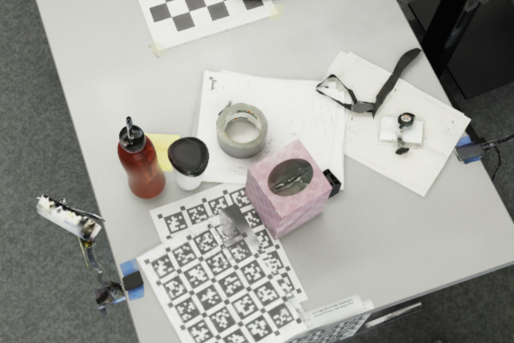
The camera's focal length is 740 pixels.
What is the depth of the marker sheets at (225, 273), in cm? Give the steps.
Real span: about 25.6 cm
Edges: (162, 307), (281, 245)
Apparent span = sqrt((281 - 162)^2 + (307 - 245)^2) = 134 px
Depth = focal length * real span / apparent span = 740 * 25.6 / 134 = 141.4 cm
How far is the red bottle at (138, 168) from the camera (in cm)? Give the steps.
Real span: about 6.2 cm
Edges: (126, 173), (158, 162)
Apparent span = sqrt((158 - 126)^2 + (173 - 162)^2) = 34 px
Depth = focal length * real span / apparent span = 740 * 6.2 / 34 = 134.9 cm
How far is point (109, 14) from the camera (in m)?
1.626
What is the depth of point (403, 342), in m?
2.070
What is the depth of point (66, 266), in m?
2.175
